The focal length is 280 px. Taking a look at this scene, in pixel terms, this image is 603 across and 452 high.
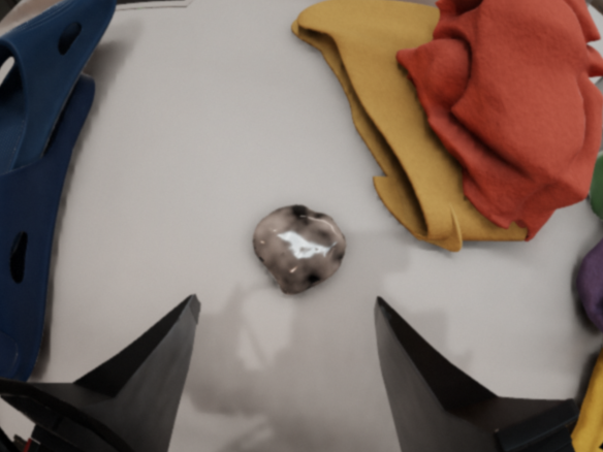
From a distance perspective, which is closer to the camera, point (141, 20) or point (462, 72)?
point (462, 72)

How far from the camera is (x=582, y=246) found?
0.159m

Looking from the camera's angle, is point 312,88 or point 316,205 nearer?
point 316,205

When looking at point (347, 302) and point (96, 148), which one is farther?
point (96, 148)

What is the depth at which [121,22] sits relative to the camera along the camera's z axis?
9.24 inches

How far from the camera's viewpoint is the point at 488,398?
5.3cm

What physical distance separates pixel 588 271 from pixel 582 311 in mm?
41

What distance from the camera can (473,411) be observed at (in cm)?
4.8

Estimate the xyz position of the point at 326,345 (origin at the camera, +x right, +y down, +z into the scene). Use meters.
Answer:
(0.014, 0.066, 0.147)

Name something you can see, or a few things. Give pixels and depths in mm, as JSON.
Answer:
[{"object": "blue slipper", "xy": [27, 109], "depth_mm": 118}, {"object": "red cloth", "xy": [475, 88], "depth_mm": 114}]

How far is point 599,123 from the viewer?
8.8cm

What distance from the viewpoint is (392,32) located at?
0.177 m

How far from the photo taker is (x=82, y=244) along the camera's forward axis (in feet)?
0.532

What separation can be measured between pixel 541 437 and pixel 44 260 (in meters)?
0.262

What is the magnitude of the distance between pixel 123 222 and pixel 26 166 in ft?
0.286

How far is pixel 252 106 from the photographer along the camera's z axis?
189 millimetres

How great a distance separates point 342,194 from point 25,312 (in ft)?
0.764

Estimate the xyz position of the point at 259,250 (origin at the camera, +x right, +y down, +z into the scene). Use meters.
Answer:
(-0.023, 0.013, 0.153)
